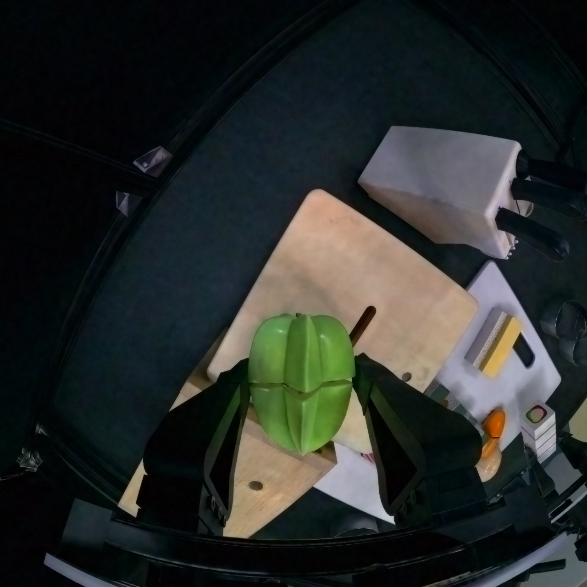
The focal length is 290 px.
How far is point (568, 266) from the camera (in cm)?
28.8
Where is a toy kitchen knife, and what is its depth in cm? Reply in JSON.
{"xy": [565, 205], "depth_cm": 11.9}
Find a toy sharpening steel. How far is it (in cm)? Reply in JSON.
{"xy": [556, 174], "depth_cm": 12.2}
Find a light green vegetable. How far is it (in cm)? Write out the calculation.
Position in the image: (321, 351)
Opposite edges: (250, 348), (353, 356)
Size in pixels = √((353 - 250)² + (356 - 348)²) = 103 px
True size ≈ 4.8 cm
Distance from the camera = focal length × true size / size in pixels = 290 × 4.8 / 103 = 13.5 cm
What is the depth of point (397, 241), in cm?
17.7
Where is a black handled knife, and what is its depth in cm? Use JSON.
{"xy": [527, 229], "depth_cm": 13.4}
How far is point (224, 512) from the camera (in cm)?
8.7
